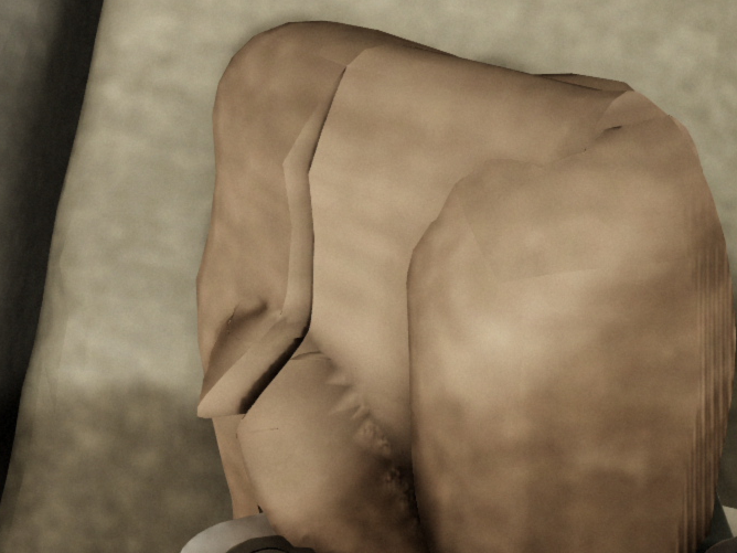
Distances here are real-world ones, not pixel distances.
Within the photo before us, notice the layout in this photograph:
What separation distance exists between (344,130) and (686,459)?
0.055m

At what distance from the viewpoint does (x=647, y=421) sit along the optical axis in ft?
0.441

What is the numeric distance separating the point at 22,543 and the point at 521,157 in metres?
0.129

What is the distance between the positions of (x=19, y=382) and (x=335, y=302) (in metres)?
0.128

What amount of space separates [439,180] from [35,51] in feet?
0.406

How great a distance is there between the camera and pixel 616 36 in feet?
0.743

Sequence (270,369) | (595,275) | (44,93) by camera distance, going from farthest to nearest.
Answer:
(44,93) → (270,369) → (595,275)

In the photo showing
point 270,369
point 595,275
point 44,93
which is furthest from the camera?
point 44,93

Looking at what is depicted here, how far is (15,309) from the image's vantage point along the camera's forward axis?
255 mm

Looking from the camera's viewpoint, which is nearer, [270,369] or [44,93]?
[270,369]

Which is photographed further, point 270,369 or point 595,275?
point 270,369

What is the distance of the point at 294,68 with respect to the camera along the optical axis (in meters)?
0.167

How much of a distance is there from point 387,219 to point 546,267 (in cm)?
2.4

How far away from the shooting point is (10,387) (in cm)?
26.0

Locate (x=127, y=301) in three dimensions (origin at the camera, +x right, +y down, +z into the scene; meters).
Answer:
(-0.041, 0.004, 0.225)

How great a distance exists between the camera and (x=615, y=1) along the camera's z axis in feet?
0.742

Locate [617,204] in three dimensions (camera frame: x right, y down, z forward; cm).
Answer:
(2.6, -0.8, 13.8)

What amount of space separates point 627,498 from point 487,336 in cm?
2.3

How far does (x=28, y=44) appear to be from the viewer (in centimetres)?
24.3

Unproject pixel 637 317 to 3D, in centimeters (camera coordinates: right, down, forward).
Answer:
(2.8, 0.4, 13.3)

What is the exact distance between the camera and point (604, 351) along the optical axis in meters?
0.132

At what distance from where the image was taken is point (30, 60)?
0.798ft
